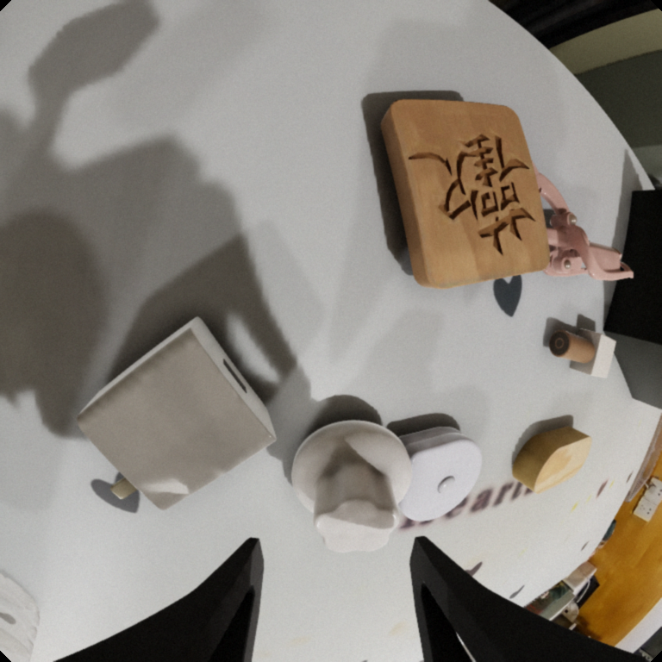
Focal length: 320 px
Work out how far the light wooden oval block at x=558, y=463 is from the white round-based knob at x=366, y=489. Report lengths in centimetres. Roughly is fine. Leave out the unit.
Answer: 17
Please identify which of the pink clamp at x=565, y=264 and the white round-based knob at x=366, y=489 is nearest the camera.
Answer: white round-based knob
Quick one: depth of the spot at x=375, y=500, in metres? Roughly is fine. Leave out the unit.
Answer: 0.09
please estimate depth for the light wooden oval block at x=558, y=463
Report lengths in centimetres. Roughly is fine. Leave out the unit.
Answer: 17
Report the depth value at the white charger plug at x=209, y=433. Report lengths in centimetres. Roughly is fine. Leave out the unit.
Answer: 8
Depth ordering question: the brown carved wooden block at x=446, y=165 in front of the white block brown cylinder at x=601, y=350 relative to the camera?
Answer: yes
